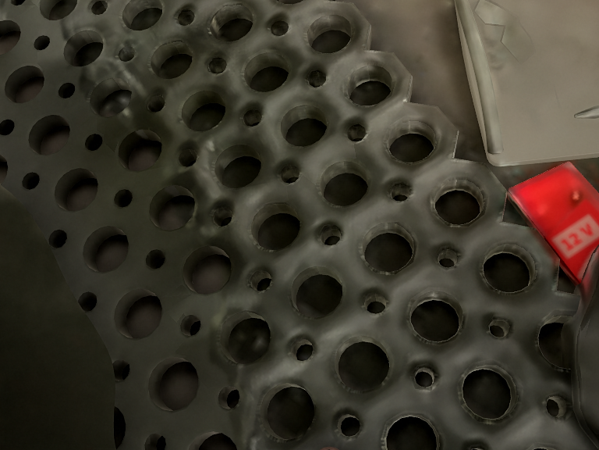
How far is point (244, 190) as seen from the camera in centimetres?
31.9

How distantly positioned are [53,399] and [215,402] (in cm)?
12.0

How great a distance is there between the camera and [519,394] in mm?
269

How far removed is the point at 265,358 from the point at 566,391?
126 millimetres

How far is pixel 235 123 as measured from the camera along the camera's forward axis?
332 mm

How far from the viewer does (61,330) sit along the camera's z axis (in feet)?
0.631

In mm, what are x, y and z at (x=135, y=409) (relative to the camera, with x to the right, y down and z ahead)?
(-73, 82, 293)

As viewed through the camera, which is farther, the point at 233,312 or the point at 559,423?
the point at 233,312

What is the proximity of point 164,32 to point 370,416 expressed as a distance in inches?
8.94

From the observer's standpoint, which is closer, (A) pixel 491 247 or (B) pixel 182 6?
(A) pixel 491 247

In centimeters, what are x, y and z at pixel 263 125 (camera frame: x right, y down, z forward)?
(-1.8, -5.0, 32.9)

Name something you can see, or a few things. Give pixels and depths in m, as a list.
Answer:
- grey perforated mat (303, 199): 0.312 m

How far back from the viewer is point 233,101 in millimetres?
336

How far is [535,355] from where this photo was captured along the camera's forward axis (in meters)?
0.273

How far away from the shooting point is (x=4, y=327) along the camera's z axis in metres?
0.161

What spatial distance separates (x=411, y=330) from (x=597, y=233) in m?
0.093

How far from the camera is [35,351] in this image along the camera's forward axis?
172 mm
